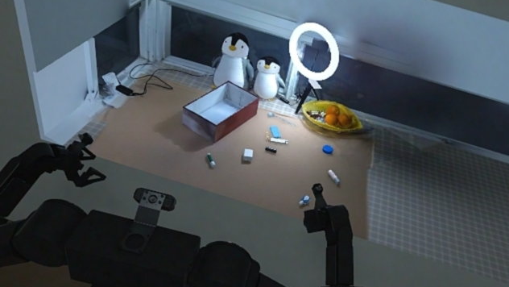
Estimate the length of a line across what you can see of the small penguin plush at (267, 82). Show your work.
Actual size: about 23.4 cm
Endpoints: (261, 57), (272, 100)
Size in the image = sqrt((272 - 261)^2 + (100 - 57)^2) = 44 px
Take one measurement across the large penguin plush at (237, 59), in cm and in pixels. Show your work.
Actual size: about 19.4 cm
Endpoints: (213, 58), (251, 61)
Size in the image = sqrt((251 - 213)^2 + (61 - 58)^2) = 38 px
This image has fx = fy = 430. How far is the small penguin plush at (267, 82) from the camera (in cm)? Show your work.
Depth = focal length * actual size / size in the image = 430 * 23.4 / 44 = 228.7 cm
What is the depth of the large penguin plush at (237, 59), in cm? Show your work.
Depth = focal length * actual size / size in the image = 430 * 19.4 / 38 = 219.5 cm
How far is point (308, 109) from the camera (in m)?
2.189
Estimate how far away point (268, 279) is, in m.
1.020
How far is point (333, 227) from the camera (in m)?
1.173
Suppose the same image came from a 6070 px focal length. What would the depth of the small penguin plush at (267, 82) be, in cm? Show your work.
Depth = focal length * actual size / size in the image = 6070 * 23.4 / 44 = 3228.1 cm
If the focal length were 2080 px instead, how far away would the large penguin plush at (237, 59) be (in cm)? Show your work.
Depth = focal length * actual size / size in the image = 2080 * 19.4 / 38 = 1061.9 cm
